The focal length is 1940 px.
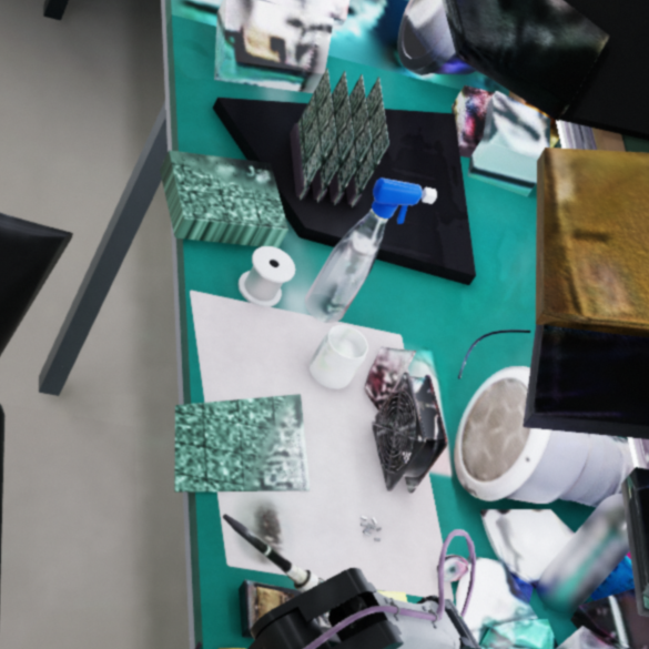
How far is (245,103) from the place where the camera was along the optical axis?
3055 millimetres

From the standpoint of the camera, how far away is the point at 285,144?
302.9cm

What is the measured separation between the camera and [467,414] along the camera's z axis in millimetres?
2753

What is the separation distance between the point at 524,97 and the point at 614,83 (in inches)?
5.86

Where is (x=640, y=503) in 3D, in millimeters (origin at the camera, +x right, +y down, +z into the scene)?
(323, 182, 1975)

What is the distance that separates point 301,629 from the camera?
190.8 centimetres

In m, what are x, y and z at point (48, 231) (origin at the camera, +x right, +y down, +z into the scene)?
(-0.418, -0.141, 2.954)

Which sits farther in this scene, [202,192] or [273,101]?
[273,101]

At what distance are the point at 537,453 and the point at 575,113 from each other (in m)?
0.480

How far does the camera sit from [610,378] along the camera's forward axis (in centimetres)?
209.0

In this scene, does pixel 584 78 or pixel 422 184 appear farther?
pixel 422 184

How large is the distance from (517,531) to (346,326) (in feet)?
1.238

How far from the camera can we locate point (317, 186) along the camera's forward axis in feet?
9.729

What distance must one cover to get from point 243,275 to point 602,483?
23.61 inches

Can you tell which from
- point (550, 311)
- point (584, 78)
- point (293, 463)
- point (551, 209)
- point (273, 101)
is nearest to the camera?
point (550, 311)

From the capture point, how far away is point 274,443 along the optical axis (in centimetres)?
265.4

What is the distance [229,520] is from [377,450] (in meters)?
0.428

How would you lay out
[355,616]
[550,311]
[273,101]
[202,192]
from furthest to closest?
[273,101] → [202,192] → [550,311] → [355,616]

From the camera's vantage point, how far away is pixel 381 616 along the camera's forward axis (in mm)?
1929

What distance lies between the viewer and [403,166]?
310.7 centimetres

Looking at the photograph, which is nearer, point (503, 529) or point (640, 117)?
point (640, 117)

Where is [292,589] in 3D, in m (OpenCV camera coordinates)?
(-0.041, 0.339, 2.479)

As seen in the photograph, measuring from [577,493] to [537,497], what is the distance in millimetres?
71
